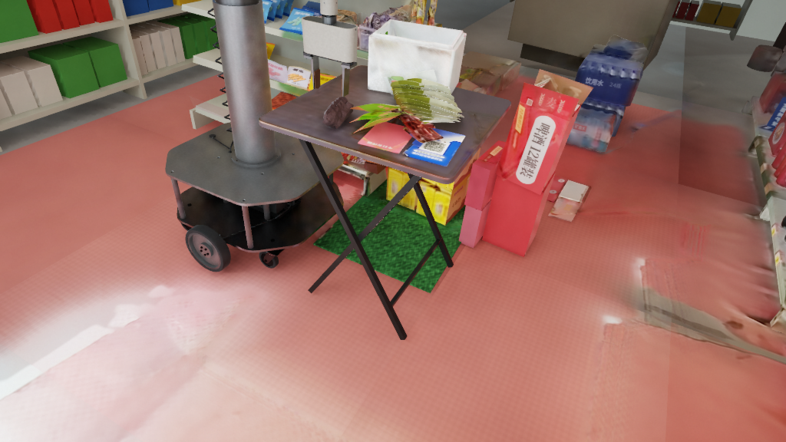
* **the red cardboard box at (528,159) tip-to-tip length (feet):** 1.4
